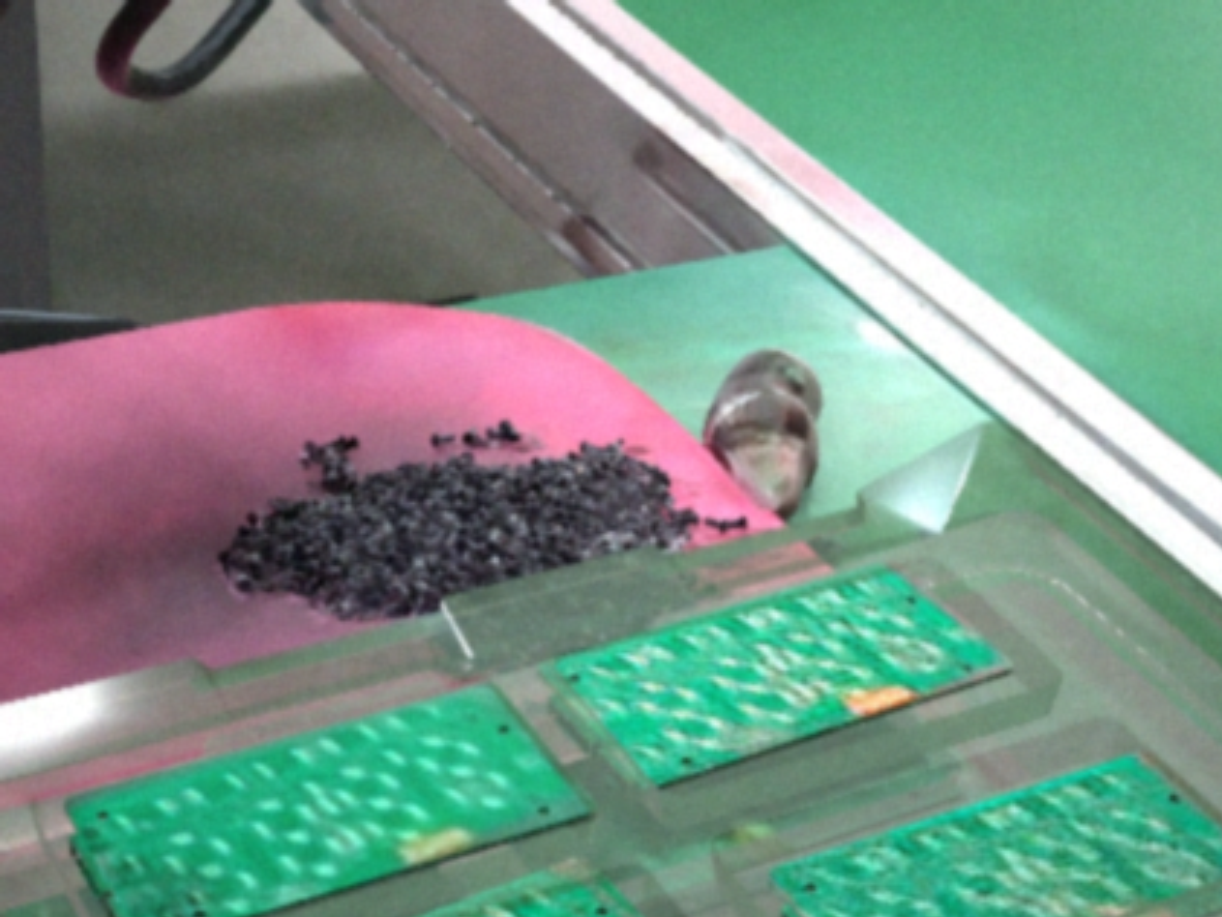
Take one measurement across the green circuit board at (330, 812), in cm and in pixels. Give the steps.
Real span: about 9.5 cm
Opposite edges: (84, 879), (545, 754)
Apparent span = sqrt((545 - 84)^2 + (879 - 754)^2) = 478 px
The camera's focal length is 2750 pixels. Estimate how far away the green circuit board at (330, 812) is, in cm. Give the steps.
Depth = focal length * real span / apparent span = 2750 * 9.5 / 478 = 54.7 cm
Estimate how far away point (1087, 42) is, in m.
1.115
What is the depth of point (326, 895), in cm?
51.8
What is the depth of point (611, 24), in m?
1.069
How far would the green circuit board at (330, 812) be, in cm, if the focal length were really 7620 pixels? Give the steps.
Depth = focal length * real span / apparent span = 7620 * 9.5 / 478 = 151.4 cm
